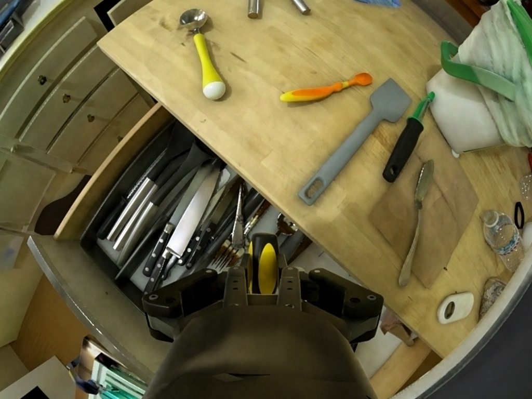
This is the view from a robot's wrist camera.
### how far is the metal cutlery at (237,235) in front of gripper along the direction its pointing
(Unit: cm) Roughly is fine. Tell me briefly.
The metal cutlery at (237,235) is 22 centimetres ahead.

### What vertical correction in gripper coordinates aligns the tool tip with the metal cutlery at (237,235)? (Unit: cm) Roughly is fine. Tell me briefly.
Go 3 centimetres down.

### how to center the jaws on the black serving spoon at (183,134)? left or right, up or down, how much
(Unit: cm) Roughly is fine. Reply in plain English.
16 centimetres left and 16 centimetres up to line up with the black serving spoon at (183,134).

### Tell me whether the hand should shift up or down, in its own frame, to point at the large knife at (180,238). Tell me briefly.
It's down.

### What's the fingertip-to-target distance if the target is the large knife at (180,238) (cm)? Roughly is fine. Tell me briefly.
The gap is 26 centimetres.

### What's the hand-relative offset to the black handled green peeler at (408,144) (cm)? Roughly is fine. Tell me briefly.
Travel 20 centimetres right, 13 centimetres up and 8 centimetres forward.

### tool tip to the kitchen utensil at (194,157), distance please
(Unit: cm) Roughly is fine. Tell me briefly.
About 27 centimetres from the kitchen utensil at (194,157).

